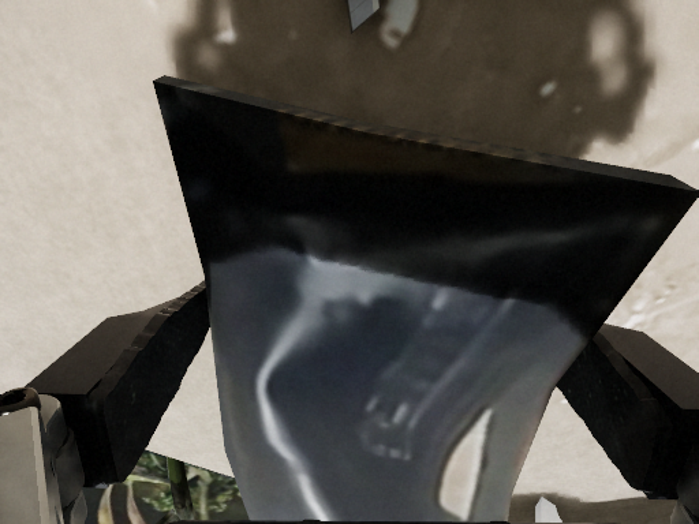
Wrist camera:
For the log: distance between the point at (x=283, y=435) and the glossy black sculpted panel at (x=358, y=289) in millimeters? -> 66
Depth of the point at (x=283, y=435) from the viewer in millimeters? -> 133
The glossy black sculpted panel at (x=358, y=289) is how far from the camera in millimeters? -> 97
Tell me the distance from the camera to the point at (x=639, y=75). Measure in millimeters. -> 126
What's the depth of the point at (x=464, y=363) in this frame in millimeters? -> 106
